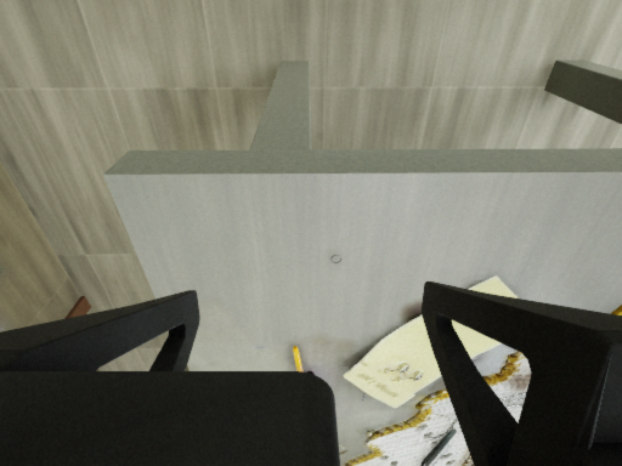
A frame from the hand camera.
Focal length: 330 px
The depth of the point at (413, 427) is 0.435 meters.
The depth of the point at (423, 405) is 0.401 meters.
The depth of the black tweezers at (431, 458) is 0.476 meters.
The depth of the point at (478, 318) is 0.091 meters.
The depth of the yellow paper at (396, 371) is 0.350 meters.
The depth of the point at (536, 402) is 0.070 meters.
